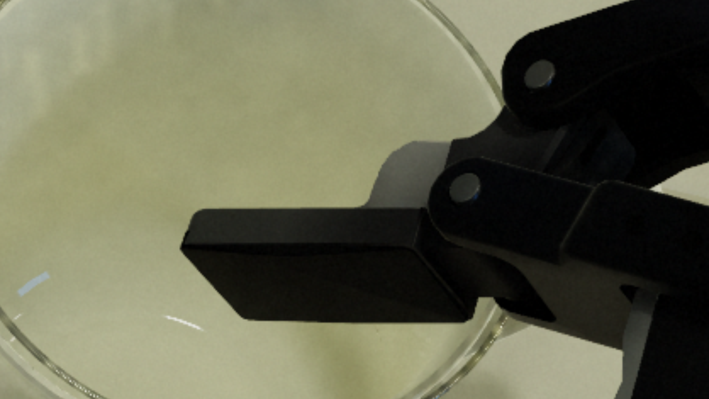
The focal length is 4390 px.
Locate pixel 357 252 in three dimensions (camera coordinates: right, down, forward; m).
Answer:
(0.000, 0.007, 0.592)

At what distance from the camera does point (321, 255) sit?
59.6cm

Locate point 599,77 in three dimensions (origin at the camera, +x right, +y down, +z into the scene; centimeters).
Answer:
(3.3, -1.6, 58.5)

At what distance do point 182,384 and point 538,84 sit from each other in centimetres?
16.5

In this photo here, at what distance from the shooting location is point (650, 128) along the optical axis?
23.82 inches

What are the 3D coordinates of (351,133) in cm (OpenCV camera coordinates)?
(0.0, -1.0, 69.7)

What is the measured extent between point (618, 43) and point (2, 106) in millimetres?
121

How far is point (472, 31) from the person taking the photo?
2.601ft

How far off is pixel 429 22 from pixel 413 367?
5.8cm

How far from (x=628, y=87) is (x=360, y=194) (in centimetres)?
12.6

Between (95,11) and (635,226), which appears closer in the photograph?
(635,226)

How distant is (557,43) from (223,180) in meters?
0.144

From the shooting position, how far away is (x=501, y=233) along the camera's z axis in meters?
0.578

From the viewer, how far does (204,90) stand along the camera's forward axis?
70.0cm

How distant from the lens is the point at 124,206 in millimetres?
732

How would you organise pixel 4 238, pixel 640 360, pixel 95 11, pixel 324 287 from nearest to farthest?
pixel 640 360 → pixel 324 287 → pixel 95 11 → pixel 4 238

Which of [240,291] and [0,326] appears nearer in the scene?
[240,291]

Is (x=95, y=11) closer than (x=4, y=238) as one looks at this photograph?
Yes

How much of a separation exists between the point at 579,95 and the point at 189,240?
0.059m

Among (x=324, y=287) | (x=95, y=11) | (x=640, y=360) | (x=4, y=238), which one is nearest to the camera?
(x=640, y=360)

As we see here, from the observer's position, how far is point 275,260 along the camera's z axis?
0.600 metres

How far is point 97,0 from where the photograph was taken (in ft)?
2.194

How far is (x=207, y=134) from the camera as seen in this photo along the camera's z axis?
2.339ft
